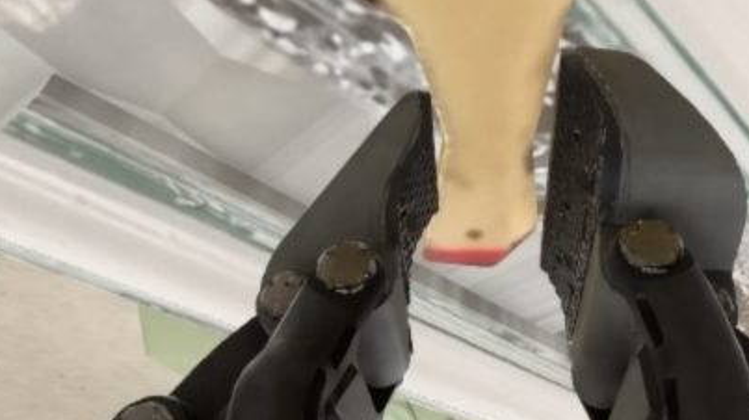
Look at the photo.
how much further does the gripper need to advance to be level with the long white molding at (119, 181)
Answer:
Roughly 5.9 centimetres
Should the jaws be shifted right to match up with the long white molding at (119, 181)?
Answer:
Nope
